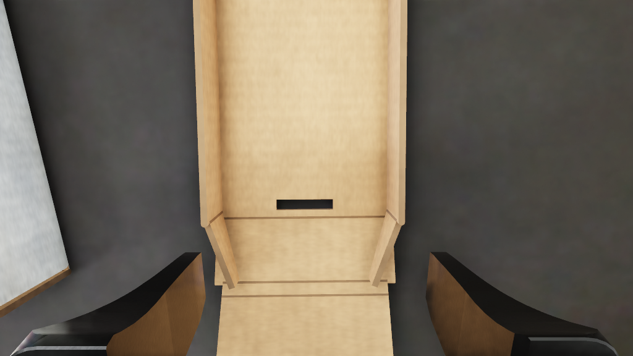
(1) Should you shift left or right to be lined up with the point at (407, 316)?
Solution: Right, as far as I can tell.
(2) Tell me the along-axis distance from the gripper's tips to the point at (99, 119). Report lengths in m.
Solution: I'd say 0.048 m.
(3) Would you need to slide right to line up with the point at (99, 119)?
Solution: No
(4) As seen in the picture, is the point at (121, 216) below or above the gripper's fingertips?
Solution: In the picture, the point at (121, 216) is above the gripper's fingertips.
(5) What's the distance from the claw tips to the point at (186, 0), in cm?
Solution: The fingertips are 12.8 cm from the point at (186, 0).
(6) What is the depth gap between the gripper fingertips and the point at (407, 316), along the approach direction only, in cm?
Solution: It's 2.5 cm.
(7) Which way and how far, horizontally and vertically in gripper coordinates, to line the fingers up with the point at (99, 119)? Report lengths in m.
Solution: The in-plane displacement from the gripper axis to the point at (99, 119) amounts to 0.095 m left and 0.049 m up.
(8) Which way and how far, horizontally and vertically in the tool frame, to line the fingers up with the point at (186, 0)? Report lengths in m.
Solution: To center the point at (186, 0) on the tool axis, the gripper moves 0.055 m left and 0.097 m up.
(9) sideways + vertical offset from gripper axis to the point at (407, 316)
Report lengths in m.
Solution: To center the point at (407, 316) on the tool axis, the gripper moves 0.042 m right and 0.039 m down.
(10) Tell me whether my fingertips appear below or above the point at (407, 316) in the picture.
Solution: The fingertips appear above the point at (407, 316) in the picture.
